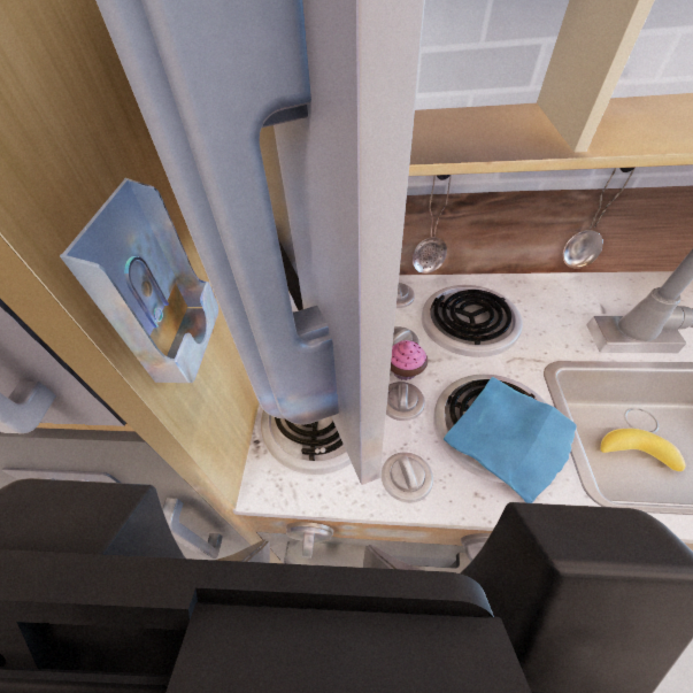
distance camera to the yellow toy banana at (632, 439) (cm) = 46.4
depth to the stove knob at (402, 470) (cm) = 38.5
the microwave door at (246, 28) distance from lens (cm) = 5.5
the spot at pixel (652, 460) depth (from camera) (cm) = 47.3
estimated depth of the blue cloth at (537, 439) (cm) = 38.7
the spot at pixel (567, 423) distance from viewpoint (cm) = 40.6
range the silver utensil at (417, 260) to the yellow toy banana at (632, 439) (cm) = 35.4
lens-to-silver utensil at (417, 260) distance (cm) = 56.8
